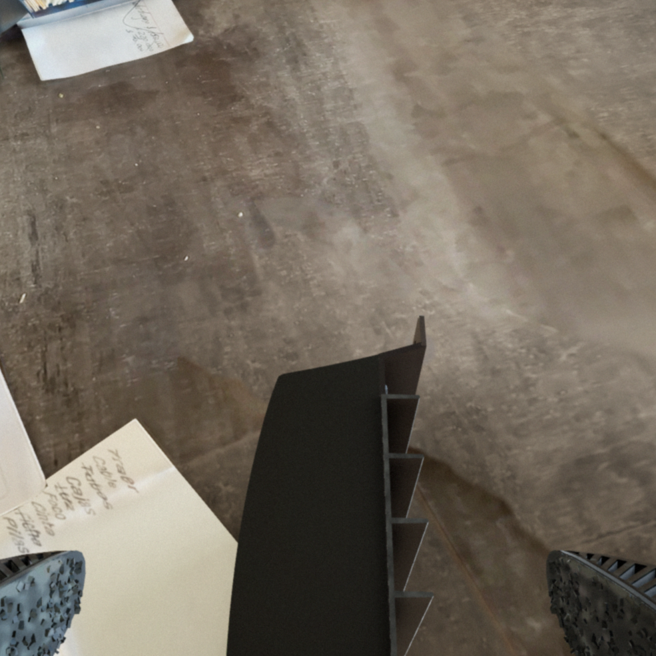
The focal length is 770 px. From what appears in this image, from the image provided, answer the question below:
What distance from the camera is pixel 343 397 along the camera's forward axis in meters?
0.224

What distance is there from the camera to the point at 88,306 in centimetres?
37.6

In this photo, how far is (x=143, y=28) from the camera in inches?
19.73

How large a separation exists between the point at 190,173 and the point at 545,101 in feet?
0.714

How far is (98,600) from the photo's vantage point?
0.963ft

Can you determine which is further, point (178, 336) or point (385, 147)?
point (385, 147)

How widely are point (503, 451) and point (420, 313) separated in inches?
3.16

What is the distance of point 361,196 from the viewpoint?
418mm

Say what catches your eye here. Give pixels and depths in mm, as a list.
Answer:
- small note slip (83, 32): 497 mm

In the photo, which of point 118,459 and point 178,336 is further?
point 178,336

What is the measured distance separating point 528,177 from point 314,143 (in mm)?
123

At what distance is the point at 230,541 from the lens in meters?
0.307

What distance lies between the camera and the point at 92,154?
17.21 inches

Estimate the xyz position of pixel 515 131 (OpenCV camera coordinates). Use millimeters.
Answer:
(110, -115, 449)

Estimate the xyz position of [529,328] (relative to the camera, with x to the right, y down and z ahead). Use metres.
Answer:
(0.097, 0.000, 0.368)

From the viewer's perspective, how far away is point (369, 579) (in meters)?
0.194

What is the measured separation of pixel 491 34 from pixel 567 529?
1.099 ft

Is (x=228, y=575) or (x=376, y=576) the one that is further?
(x=228, y=575)
